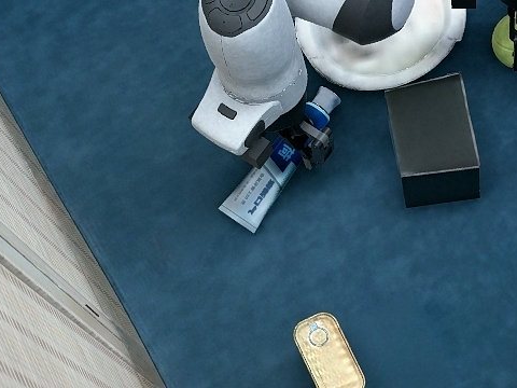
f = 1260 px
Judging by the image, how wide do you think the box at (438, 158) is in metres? ~0.09 m
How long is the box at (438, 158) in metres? ~0.14 m
